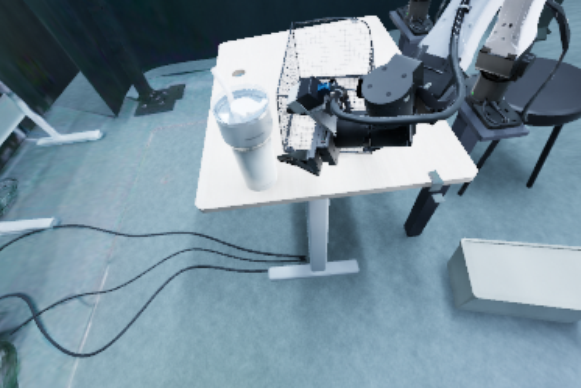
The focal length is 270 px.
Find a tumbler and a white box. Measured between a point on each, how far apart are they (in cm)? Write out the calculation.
Tumbler: pixel (246, 136), depth ≈ 46.7 cm
White box: pixel (525, 279), depth ≈ 82.2 cm
Difference in the image plane ≈ 88.0 cm
Depth difference = 82.2 - 46.7 = 35.5 cm
Straight-line distance = √(difference in the image plane² + depth difference²) = √(88.0² + 35.5²) = 94.9 cm
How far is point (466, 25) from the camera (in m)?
0.34
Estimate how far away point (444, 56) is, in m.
0.36
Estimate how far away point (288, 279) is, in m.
1.09
